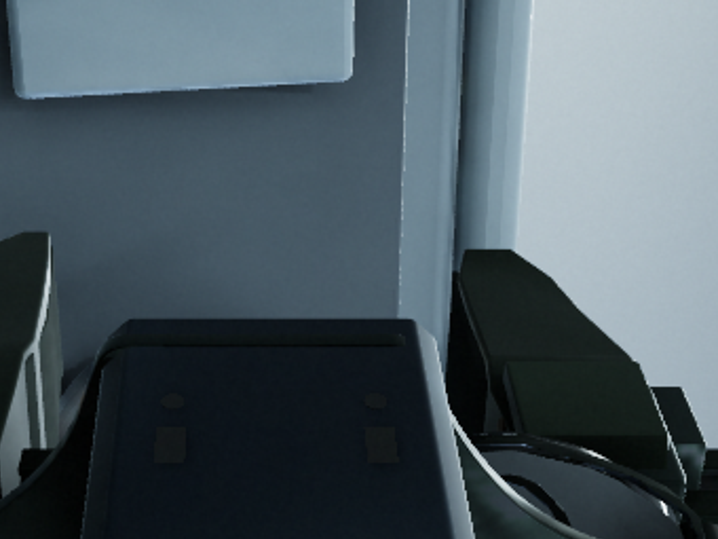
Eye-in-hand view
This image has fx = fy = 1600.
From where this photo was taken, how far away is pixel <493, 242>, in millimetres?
Around 255 millimetres.

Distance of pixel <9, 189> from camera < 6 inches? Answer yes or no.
No.

